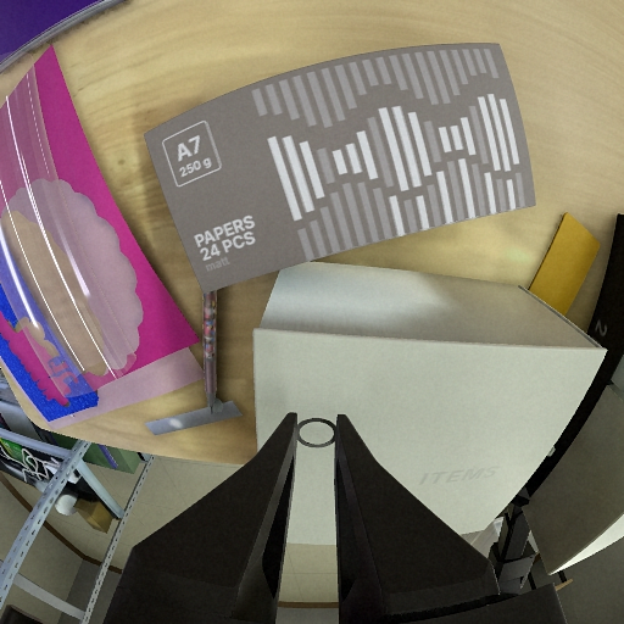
Q: What's the depth to the grey strip located at (198, 417)? Tell me briefly.
A: It's about 27.5 cm away.
Q: Tell me the distance from the viewpoint to pixel (322, 99). Tell me briefly.
A: That's 11.8 cm.
Q: From the camera, how far is the grey-brown paper box located at (434, 106)? Tell me briefly.
A: 11.7 cm or so.
Q: Depth of the yellow flat slab located at (572, 244) from the viewer? Tell me briefly.
A: 19.0 cm from the camera.
Q: Camera-to-pink patterned pen located at (209, 362) range? Tell me briefly.
A: Its depth is about 23.5 cm.
Q: Is it more than 42 cm from the camera to the magenta card sheet located at (79, 160)?
A: No.
